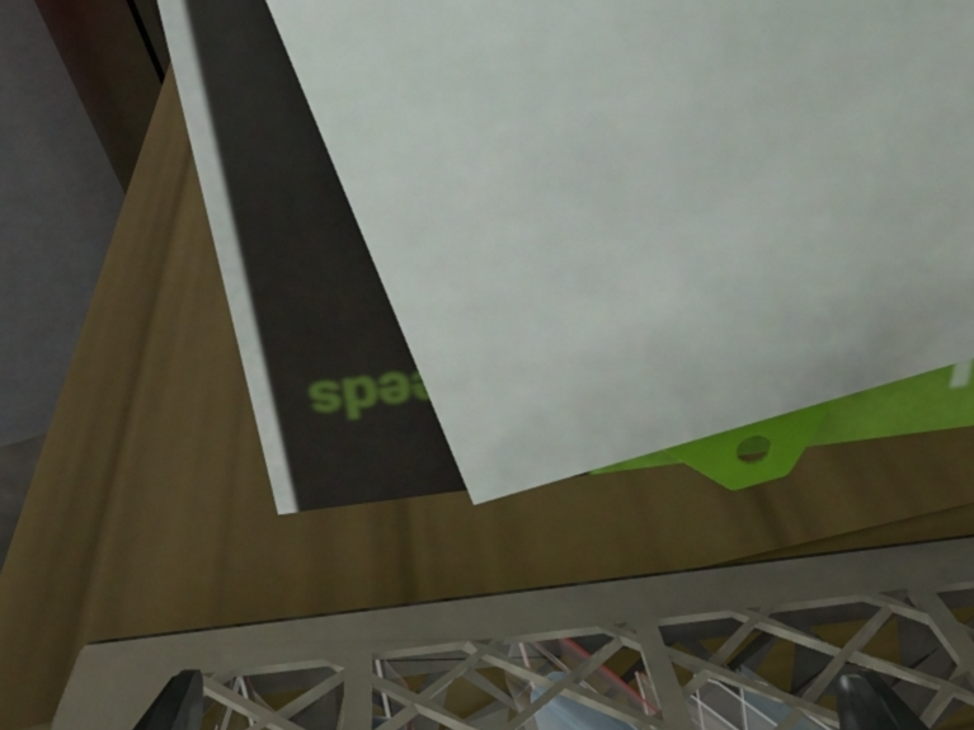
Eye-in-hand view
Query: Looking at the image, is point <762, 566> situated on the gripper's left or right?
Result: Right
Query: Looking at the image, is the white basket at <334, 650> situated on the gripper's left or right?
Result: Left
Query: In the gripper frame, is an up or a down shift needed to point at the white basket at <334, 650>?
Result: Down
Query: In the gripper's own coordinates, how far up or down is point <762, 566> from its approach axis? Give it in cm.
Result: Down 5.7 centimeters
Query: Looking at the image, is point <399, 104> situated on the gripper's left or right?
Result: Left
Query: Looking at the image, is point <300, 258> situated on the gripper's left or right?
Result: Left
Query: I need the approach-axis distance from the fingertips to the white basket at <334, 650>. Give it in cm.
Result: 6.7 centimeters
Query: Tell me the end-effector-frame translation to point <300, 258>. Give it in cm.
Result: Left 3.2 centimeters, up 3.1 centimeters, forward 5.3 centimeters
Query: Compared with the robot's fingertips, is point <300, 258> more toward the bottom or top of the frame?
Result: Top
